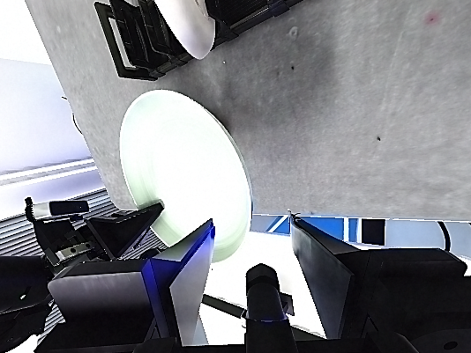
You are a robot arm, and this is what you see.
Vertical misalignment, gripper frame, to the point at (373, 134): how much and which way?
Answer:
4.2 cm up
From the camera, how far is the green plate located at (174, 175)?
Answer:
24.6 cm
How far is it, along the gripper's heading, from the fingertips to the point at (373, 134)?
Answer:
16.4 cm
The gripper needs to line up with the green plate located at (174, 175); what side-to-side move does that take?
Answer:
9.1 cm left
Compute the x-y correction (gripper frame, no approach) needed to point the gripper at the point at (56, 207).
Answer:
25.2 cm left, 4.6 cm down
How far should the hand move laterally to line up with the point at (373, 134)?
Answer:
18.1 cm right
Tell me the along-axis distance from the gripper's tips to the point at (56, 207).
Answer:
12.6 cm
